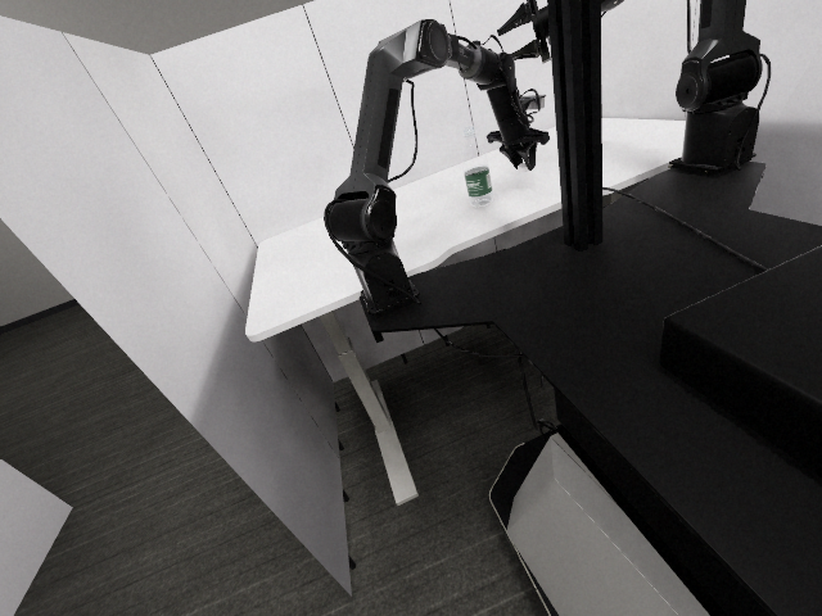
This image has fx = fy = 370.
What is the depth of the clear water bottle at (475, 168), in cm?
80.8
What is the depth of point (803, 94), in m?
0.767
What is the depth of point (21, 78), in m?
0.483
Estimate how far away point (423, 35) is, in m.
0.528
